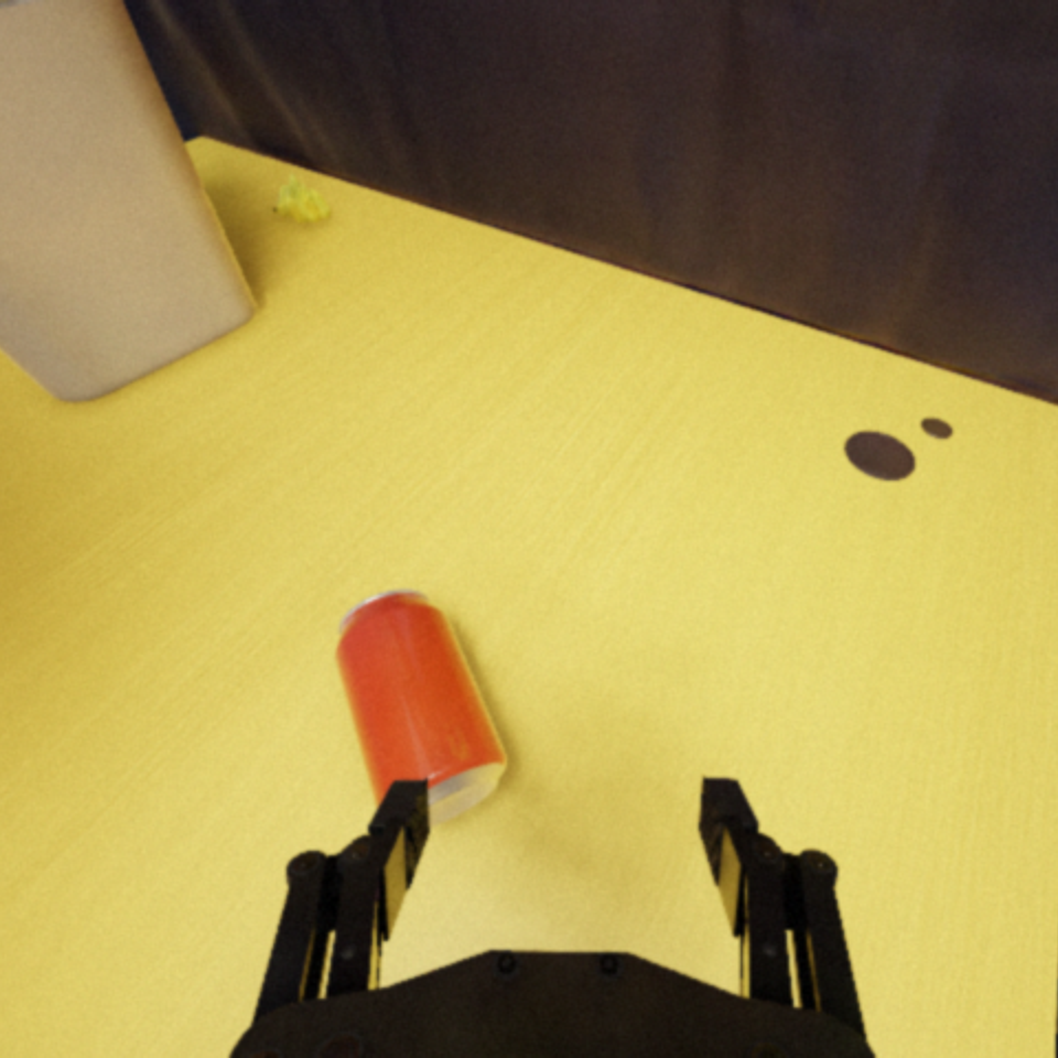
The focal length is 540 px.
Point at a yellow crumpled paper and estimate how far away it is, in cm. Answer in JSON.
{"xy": [307, 208], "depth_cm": 65.2}
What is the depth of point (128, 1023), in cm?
24.0
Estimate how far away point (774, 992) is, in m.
0.086
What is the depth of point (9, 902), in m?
0.265
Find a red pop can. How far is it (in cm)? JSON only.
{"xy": [402, 635], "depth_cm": 28.2}
